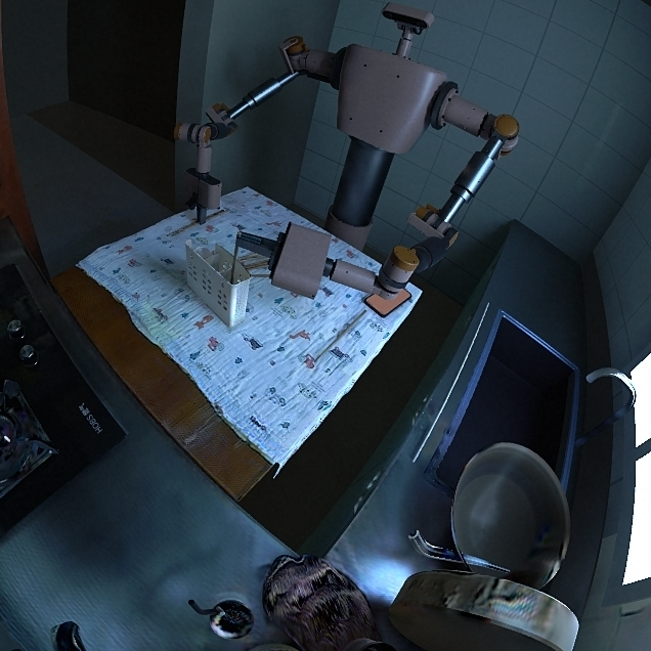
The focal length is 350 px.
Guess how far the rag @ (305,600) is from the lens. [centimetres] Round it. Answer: 46 cm
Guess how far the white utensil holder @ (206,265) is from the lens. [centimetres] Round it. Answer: 74 cm
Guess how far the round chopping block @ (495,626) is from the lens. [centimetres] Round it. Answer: 27 cm
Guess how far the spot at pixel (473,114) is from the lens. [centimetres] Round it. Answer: 80 cm
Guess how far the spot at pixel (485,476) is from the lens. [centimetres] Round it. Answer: 65 cm
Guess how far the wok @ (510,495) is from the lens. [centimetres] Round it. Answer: 65 cm
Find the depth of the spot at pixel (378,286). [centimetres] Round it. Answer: 66 cm
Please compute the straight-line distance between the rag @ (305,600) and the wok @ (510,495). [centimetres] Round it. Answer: 49 cm
